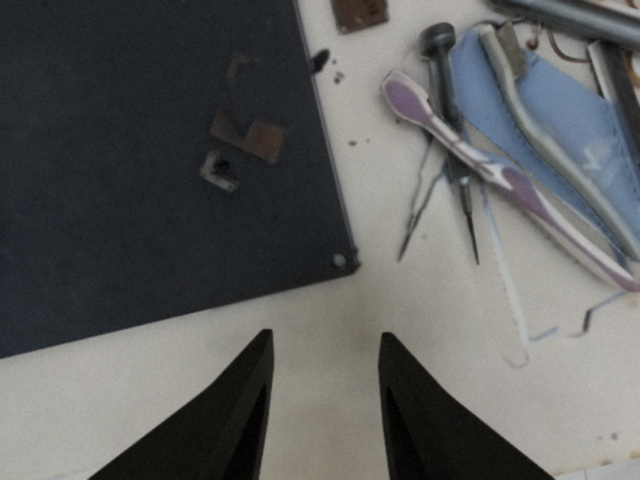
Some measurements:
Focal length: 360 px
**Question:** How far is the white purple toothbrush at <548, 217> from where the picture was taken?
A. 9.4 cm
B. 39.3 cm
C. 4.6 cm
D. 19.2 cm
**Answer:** D

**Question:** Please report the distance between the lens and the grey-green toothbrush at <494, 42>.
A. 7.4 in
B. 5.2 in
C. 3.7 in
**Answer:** A

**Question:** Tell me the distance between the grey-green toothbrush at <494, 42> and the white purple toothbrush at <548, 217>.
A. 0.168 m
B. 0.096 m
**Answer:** B

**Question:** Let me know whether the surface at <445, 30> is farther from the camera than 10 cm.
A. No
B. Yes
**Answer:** B

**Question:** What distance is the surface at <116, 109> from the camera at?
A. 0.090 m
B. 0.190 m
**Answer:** B

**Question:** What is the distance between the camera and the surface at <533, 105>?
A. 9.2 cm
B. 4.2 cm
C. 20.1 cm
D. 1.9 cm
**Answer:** C

